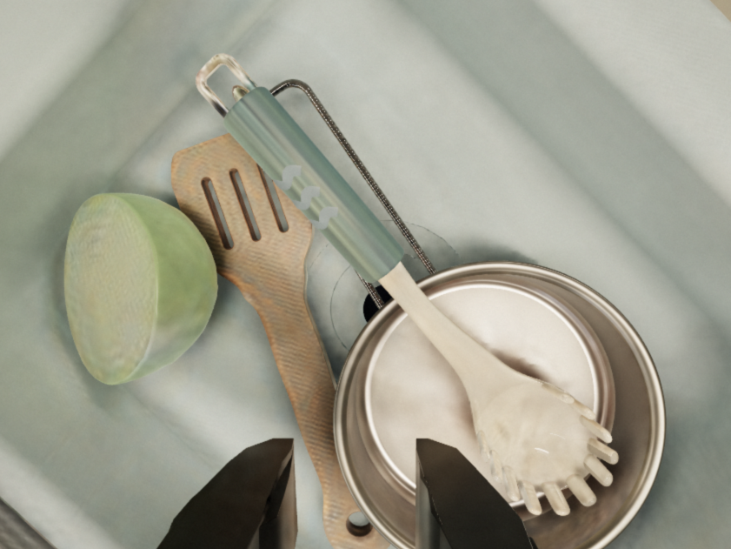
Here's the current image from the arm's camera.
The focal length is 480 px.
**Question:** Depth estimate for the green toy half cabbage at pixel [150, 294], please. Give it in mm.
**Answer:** 131

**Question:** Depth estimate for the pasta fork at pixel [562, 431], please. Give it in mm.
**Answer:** 164

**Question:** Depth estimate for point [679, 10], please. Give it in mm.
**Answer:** 107

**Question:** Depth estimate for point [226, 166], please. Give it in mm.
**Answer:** 164

